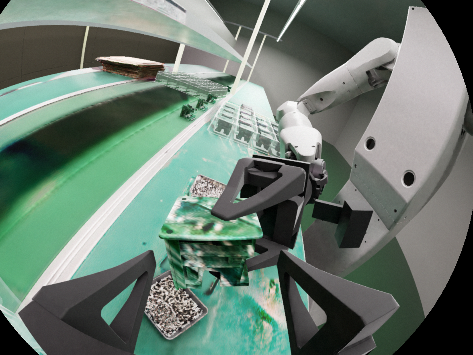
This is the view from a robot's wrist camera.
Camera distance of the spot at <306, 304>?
Roughly 240 mm.
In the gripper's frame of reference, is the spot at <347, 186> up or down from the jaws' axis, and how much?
66 mm down.
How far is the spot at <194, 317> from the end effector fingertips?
Roughly 180 mm.
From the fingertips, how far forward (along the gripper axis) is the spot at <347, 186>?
Roughly 284 mm.
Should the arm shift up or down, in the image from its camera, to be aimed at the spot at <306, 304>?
Down.
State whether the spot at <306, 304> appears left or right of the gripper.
Right.
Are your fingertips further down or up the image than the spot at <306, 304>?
Up.
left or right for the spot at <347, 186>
Right.
